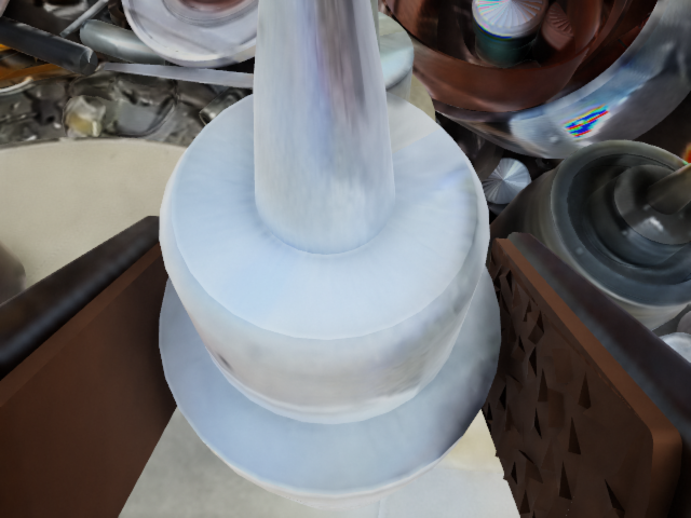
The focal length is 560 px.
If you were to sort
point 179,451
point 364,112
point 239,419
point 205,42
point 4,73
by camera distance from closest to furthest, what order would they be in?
1. point 364,112
2. point 239,419
3. point 179,451
4. point 205,42
5. point 4,73

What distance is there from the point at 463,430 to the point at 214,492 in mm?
158

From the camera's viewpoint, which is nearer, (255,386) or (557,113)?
(255,386)

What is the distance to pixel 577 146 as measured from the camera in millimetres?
232

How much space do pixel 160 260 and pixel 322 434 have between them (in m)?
0.030

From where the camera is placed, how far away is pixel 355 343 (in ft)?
0.136

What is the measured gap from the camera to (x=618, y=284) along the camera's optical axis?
16.1 cm

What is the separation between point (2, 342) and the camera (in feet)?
0.147

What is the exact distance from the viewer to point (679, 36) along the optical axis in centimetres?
21.0

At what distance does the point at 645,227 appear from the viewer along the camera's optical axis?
0.159m

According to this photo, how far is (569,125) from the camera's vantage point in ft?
0.715

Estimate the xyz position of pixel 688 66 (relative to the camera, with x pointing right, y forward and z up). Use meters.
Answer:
(0.136, 0.221, 0.076)

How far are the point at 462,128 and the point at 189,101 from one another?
0.140 metres

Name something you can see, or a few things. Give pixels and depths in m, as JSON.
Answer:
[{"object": "grey strip", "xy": [239, 80], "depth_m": 0.248}]

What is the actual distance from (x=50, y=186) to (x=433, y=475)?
0.663 feet

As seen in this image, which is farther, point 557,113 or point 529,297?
point 557,113

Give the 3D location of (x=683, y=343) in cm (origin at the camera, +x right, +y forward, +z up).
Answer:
(10.9, 18.0, -2.7)

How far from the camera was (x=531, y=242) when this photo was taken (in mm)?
77
